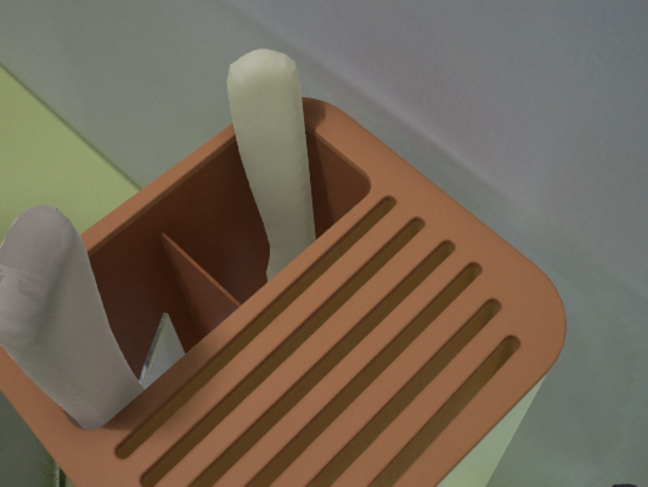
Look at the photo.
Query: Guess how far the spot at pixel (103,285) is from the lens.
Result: 283 mm.
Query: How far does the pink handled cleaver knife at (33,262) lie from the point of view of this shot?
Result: 174 mm.
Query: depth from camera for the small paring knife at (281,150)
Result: 282 mm.
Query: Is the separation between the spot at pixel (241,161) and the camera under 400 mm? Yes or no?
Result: Yes.
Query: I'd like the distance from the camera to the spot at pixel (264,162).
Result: 285 mm.
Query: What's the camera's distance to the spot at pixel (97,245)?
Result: 266 mm.
